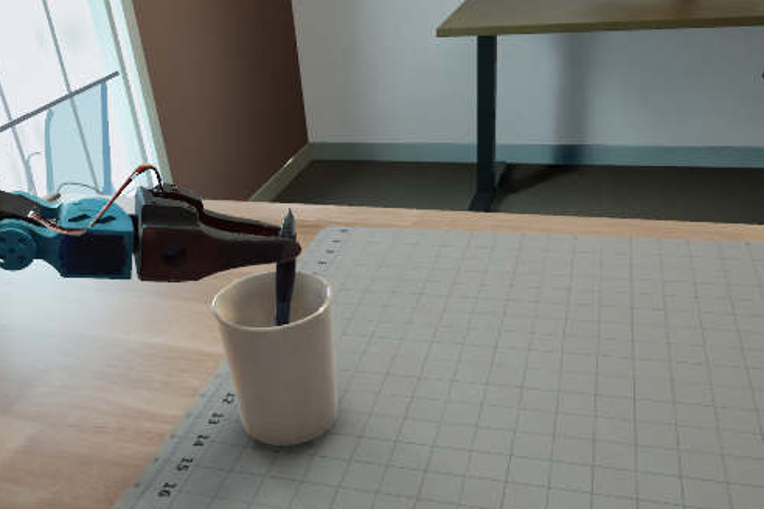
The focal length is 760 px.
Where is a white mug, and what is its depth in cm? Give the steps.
Position in the image: (277, 368)
Endpoints: (271, 271), (279, 445)
Size in the image = sqrt((279 - 271)^2 + (445 - 271)^2) = 174 px
Actual size: about 12.1 cm
Depth = focal length * actual size / size in the image = 760 * 12.1 / 174 = 52.9 cm
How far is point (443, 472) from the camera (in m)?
0.489
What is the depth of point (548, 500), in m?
0.460
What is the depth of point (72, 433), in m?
0.567
